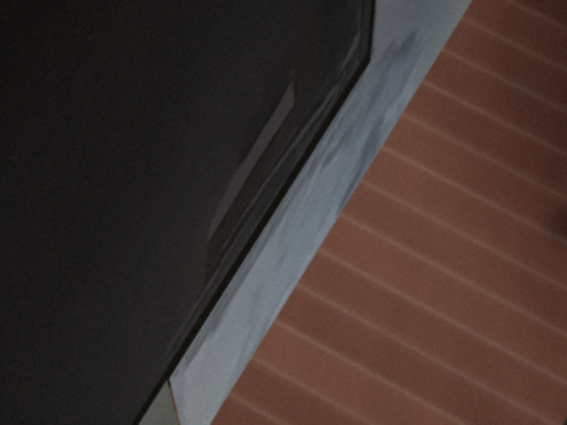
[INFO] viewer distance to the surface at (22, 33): 74.3 cm
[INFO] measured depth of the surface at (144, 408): 153.4 cm
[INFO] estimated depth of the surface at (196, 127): 105.6 cm
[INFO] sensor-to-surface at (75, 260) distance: 96.6 cm
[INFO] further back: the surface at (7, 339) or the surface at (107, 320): the surface at (107, 320)
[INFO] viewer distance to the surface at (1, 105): 76.0 cm
